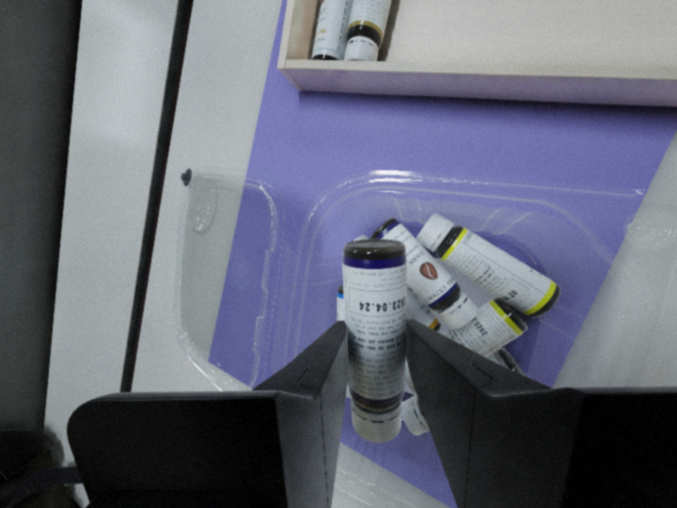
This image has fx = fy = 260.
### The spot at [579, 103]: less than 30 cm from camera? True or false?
True.

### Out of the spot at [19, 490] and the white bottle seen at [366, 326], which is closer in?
The white bottle seen at [366, 326].

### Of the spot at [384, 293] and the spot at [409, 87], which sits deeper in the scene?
The spot at [409, 87].

